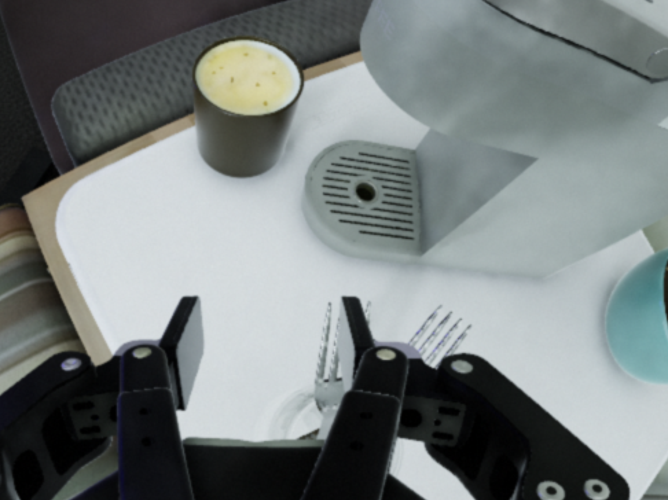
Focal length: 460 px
To face the dark brown tapered cup @ 242,124 head-on, the hand should translate 27 mm left and 57 mm up.
With respect to the gripper tips, the lateral displacement of the drip tray grate is 75 mm right.
The gripper is lined up with the gray coffee maker @ 564,89 once it moves 132 mm right and 87 mm up.
The side of the gripper that the coffee maker drip tray @ 318,221 is on is the right.
With respect to the fingers, the surface at 426,66 is located on the right.
In the wrist camera view, aligning the jaws with the surface at 590,438 takes a move of 318 mm right and 229 mm down.
The approach depth from the fingertips to the dark brown tapered cup @ 242,124 is about 199 mm.
